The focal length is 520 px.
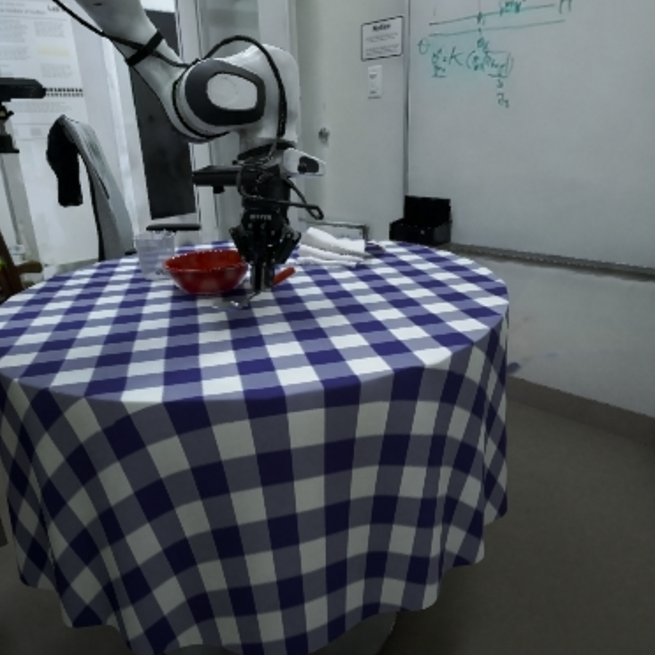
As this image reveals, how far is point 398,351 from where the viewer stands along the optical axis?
66.5 cm

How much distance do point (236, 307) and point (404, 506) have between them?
36.2 centimetres

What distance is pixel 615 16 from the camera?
56.85 inches

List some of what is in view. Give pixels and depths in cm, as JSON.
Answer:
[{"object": "office chair", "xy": [62, 145], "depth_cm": 169.5}, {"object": "clear jug", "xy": [161, 243], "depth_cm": 100.3}, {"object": "red bowl", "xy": [185, 266], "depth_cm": 98.6}, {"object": "white towel", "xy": [330, 254], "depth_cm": 108.6}]

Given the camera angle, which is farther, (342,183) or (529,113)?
(342,183)

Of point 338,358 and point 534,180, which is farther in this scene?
point 534,180

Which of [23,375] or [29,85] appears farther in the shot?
[29,85]

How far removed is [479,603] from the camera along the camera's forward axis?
1195 millimetres

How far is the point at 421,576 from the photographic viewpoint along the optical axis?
2.322 ft

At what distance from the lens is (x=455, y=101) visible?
72.05 inches

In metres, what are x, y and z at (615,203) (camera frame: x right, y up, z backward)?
(0.859, 0.376, -1.584)

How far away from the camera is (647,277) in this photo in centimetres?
159.9

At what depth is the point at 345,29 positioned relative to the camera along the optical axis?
207.0 cm

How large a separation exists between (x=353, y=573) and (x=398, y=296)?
1.388 ft

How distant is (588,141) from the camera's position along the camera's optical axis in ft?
5.191

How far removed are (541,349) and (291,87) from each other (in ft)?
4.859

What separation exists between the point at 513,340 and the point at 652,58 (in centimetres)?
96.7

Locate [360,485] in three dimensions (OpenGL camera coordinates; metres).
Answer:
(0.037, -0.187, -0.633)
